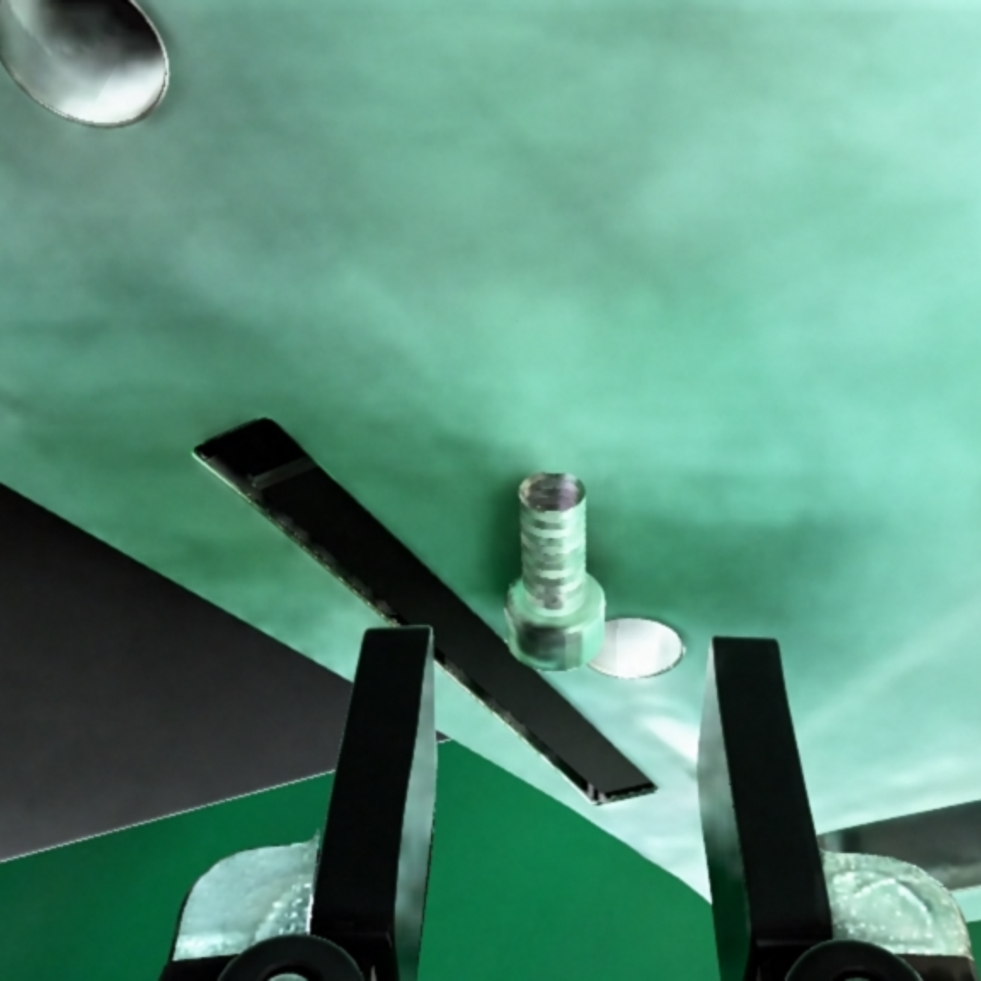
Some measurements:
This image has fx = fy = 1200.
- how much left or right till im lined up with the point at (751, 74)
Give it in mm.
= 15 right
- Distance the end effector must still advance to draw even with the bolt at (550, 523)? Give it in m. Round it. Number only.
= 0.01
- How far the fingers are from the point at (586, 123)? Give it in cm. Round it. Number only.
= 6
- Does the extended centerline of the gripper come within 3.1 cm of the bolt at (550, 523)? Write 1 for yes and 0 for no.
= 1
